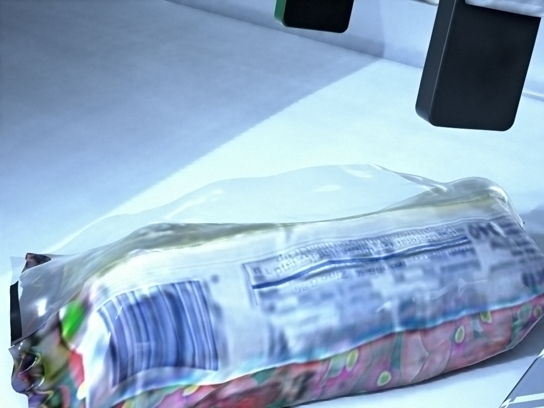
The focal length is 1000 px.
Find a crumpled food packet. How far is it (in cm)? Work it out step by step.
Pixel: (175, 330)
Endpoints: (10, 329), (541, 251)
Size in pixels = sqrt((541 - 10)^2 + (329 - 251)^2) = 537 px
True size ≈ 15.5 cm
Depth = focal length * true size / size in pixels = 1000 * 15.5 / 537 = 28.9 cm
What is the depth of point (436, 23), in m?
0.209
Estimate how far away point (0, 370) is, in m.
0.289
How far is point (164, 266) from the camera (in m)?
0.271
